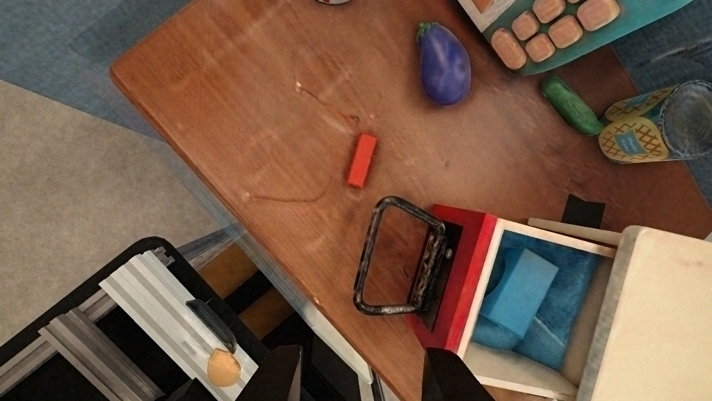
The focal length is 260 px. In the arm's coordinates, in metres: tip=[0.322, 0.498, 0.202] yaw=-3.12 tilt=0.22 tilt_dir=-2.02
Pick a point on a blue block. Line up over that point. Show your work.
Blue block: pixel (524, 271)
Spot straight below the gripper: (343, 257)
Gap right in the picture ~ 0.131 m
Gap up in the picture ~ 0.006 m (as if seen from straight overhead; perspective puts the point's pixel below the landing spot)
Picture right, in the arm's axes = (cos(yaw), sin(yaw)) = (cos(-3.12), sin(-3.12)) = (-1.000, -0.022)
Picture up, in the arm's axes = (-sin(yaw), cos(yaw)) = (0.022, -1.000)
Move = gap right * picture right + gap up * picture up = 0.131 * (-1.000, -0.022) + 0.006 * (0.022, -1.000) = (-0.131, -0.009) m
New position = tip + move = (0.322, 0.498) + (-0.131, -0.009) = (0.191, 0.489) m
Distance to move = sqrt((-0.131)**2 + (-0.009)**2) = 0.131 m
Lined up before moving (within 0.02 m)? 0.131 >= 0.02, so no
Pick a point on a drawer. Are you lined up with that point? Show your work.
Drawer: pixel (448, 239)
Spot straight below the gripper: (343, 257)
Gap right in the picture ~ 0.082 m
Gap up in the picture ~ 0.027 m
Picture right, in the arm's axes = (cos(yaw), sin(yaw)) = (cos(-3.12), sin(-3.12)) = (-1.000, -0.022)
Picture up, in the arm's axes = (-sin(yaw), cos(yaw)) = (0.022, -1.000)
Move = gap right * picture right + gap up * picture up = 0.082 * (-1.000, -0.022) + 0.027 * (0.022, -1.000) = (-0.081, -0.029) m
New position = tip + move = (0.322, 0.498) + (-0.081, -0.029) = (0.241, 0.469) m
Distance to move = sqrt((-0.081)**2 + (-0.029)**2) = 0.086 m
Lined up (within 0.02 m)? 0.086 >= 0.02, so no
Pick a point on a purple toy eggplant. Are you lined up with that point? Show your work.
Purple toy eggplant: pixel (438, 42)
Spot straight below the gripper: (343, 257)
Gap right in the picture ~ 0.078 m
Gap up in the picture ~ 0.188 m
Picture right, in the arm's axes = (cos(yaw), sin(yaw)) = (cos(-3.12), sin(-3.12)) = (-1.000, -0.022)
Picture up, in the arm's axes = (-sin(yaw), cos(yaw)) = (0.022, -1.000)
Move = gap right * picture right + gap up * picture up = 0.078 * (-1.000, -0.022) + 0.188 * (0.022, -1.000) = (-0.074, -0.190) m
New position = tip + move = (0.322, 0.498) + (-0.074, -0.190) = (0.248, 0.308) m
Distance to move = sqrt((-0.074)**2 + (-0.190)**2) = 0.204 m
Lined up (within 0.02 m)? 0.204 >= 0.02, so no
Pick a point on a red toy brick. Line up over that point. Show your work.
Red toy brick: pixel (359, 165)
Spot straight below the gripper: (343, 257)
Gap right in the picture ~ 0.015 m
Gap up in the picture ~ 0.089 m
Picture right, in the arm's axes = (cos(yaw), sin(yaw)) = (cos(-3.12), sin(-3.12)) = (-1.000, -0.022)
Picture up, in the arm's axes = (-sin(yaw), cos(yaw)) = (0.022, -1.000)
Move = gap right * picture right + gap up * picture up = 0.015 * (-1.000, -0.022) + 0.089 * (0.022, -1.000) = (-0.013, -0.089) m
New position = tip + move = (0.322, 0.498) + (-0.013, -0.089) = (0.309, 0.409) m
Distance to move = sqrt((-0.013)**2 + (-0.089)**2) = 0.090 m
Lined up before moving (within 0.02 m)? 0.090 >= 0.02, so no
